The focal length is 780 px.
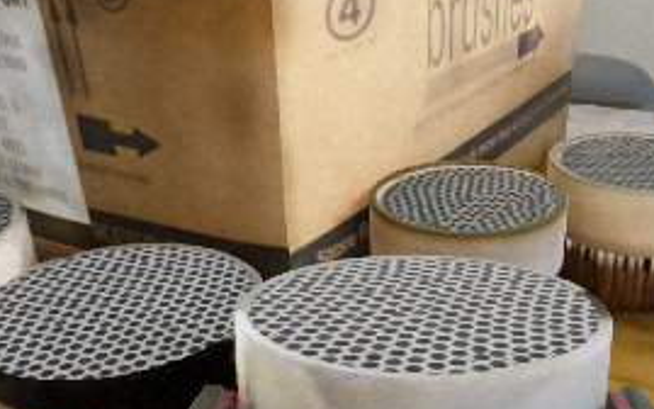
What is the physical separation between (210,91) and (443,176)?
107mm

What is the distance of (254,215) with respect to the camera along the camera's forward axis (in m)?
0.299

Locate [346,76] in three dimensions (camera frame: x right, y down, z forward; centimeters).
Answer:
(0.9, -4.8, 30.3)

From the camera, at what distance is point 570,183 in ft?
1.083

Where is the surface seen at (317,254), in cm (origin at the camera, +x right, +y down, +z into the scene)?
(-0.3, 2.0, 31.0)

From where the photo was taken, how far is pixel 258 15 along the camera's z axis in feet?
0.873

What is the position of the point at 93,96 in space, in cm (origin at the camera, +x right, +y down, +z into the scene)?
(-8.9, -4.1, 31.8)

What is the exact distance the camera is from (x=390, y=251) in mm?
302

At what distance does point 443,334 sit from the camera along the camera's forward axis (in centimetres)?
15.2

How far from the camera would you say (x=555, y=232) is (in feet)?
0.963

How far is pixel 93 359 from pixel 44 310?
3.5cm

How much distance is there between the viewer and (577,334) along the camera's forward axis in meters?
0.150

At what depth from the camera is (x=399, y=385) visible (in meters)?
0.131

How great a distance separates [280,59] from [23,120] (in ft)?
0.447

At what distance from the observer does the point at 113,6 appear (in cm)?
29.3
